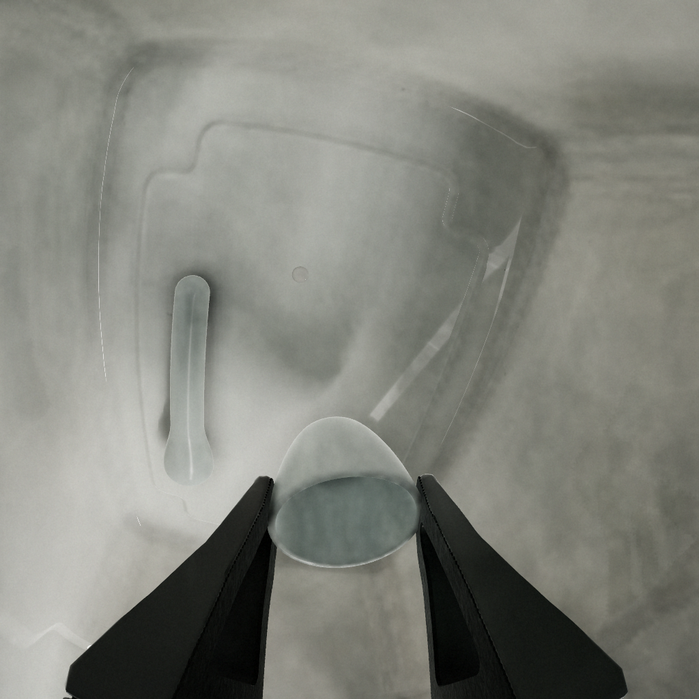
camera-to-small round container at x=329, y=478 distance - 0.078 meters
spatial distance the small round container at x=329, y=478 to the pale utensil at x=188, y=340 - 0.076 meters
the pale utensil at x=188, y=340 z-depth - 0.118 meters
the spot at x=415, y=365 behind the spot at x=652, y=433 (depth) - 0.078 meters
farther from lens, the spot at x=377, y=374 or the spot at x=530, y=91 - the spot at x=377, y=374
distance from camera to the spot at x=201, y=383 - 0.130 meters
